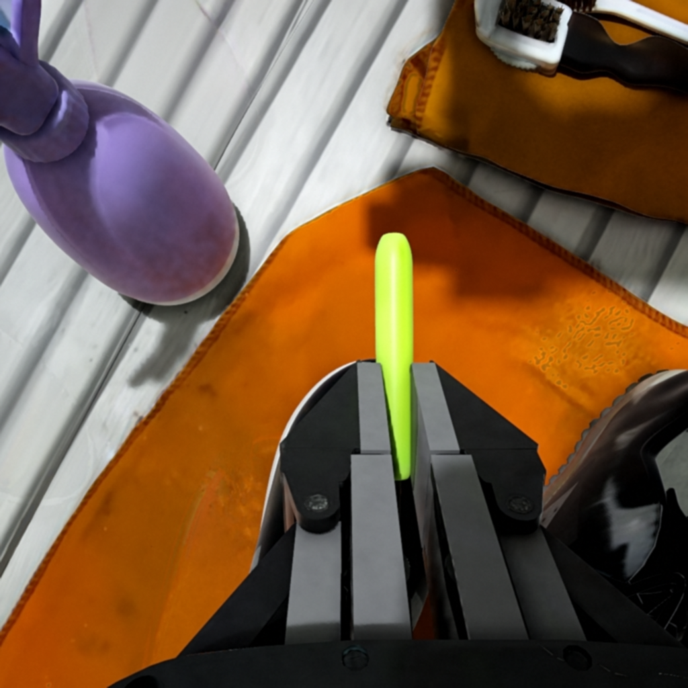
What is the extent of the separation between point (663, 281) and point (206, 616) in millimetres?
323

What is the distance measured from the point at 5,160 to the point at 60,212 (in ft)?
0.085

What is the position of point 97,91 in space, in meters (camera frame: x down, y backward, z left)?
(-0.092, -0.210, 0.090)

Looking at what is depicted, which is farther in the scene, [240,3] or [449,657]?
[240,3]

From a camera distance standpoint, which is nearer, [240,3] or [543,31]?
[543,31]

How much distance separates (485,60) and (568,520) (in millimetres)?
256

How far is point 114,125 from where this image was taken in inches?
8.22

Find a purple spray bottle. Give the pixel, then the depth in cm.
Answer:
[170, 238], 25.3 cm

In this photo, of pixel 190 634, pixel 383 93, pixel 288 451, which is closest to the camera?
pixel 288 451

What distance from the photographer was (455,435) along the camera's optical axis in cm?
12.1

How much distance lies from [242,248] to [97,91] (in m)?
0.138

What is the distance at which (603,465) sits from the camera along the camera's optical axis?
26.8cm

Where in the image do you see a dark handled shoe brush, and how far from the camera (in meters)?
(541, 33), 0.329 meters

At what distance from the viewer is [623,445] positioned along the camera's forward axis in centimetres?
26.7

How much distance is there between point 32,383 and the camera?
0.332 metres

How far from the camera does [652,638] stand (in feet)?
0.280

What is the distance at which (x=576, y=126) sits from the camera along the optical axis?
1.106ft

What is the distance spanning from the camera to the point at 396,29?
1.156 ft

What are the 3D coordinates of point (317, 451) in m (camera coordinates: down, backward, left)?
(0.022, -0.117, 0.005)
